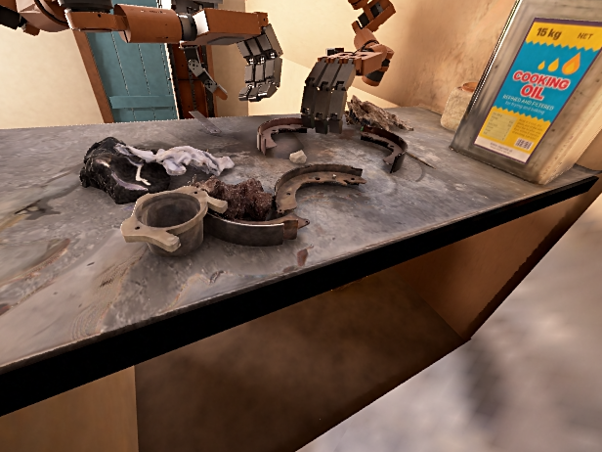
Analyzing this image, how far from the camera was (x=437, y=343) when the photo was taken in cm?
117.0

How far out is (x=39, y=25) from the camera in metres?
0.483

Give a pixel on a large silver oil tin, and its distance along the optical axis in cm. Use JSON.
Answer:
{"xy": [532, 83], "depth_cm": 57.5}

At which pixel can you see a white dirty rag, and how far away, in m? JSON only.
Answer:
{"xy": [200, 158], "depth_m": 0.466}

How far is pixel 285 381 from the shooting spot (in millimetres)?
998

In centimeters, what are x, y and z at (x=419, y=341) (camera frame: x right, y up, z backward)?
(51.0, -49.6, -116.9)

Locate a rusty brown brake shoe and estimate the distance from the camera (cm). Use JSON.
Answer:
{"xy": [268, 129], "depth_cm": 68.3}

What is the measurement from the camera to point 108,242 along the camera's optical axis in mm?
360

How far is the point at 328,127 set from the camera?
26.41 inches

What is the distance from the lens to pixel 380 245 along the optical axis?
400 mm

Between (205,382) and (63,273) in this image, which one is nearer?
(63,273)

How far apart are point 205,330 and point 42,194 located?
36.0 centimetres

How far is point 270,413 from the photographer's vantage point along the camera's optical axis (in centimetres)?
91.5

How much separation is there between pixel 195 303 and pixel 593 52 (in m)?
0.792

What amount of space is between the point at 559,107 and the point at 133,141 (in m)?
0.906

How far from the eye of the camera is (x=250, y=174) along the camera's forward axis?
538 millimetres

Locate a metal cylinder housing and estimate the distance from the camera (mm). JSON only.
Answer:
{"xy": [183, 220], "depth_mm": 388}

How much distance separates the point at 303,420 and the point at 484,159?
959mm

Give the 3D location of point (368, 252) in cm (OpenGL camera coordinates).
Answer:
(9.9, -3.9, -39.7)

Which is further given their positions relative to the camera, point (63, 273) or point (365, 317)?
point (365, 317)
